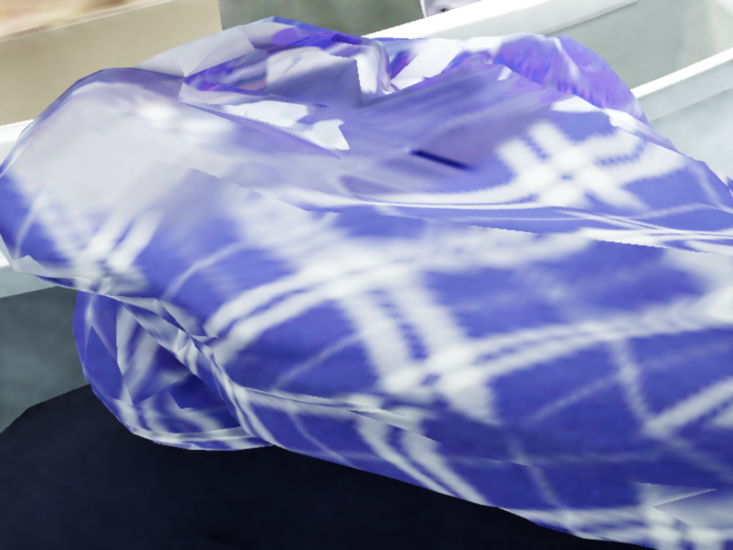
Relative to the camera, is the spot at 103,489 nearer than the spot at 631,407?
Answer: No
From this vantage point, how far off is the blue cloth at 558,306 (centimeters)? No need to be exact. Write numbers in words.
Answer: Forty-nine centimetres
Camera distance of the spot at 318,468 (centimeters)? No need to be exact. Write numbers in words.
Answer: Fifty-nine centimetres
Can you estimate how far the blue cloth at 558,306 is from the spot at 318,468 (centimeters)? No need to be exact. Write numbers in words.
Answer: Thirteen centimetres
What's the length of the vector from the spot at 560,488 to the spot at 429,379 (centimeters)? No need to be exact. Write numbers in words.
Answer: Four centimetres
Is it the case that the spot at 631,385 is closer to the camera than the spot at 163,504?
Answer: Yes
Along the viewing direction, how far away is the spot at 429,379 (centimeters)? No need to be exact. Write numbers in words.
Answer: Forty-eight centimetres
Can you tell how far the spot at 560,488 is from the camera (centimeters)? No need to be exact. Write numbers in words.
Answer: Forty-eight centimetres
